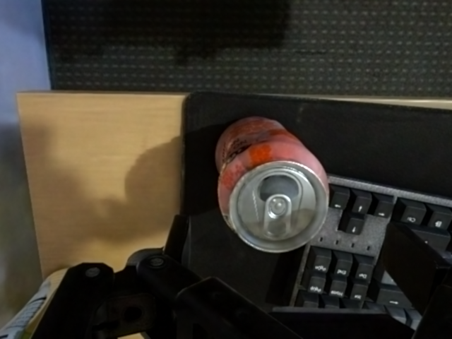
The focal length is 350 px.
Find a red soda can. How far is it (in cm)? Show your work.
Position in the image: (295, 211)
Edge pixels: (228, 224), (305, 147)
Apparent span = sqrt((305 - 228)^2 + (224 - 147)^2) = 109 px
Actual span ≈ 6.2 cm
Distance from the camera = focal length * actual span / apparent span = 350 * 6.2 / 109 = 19.9 cm
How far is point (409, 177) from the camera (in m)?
0.31
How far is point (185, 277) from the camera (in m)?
0.10
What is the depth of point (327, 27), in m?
1.00
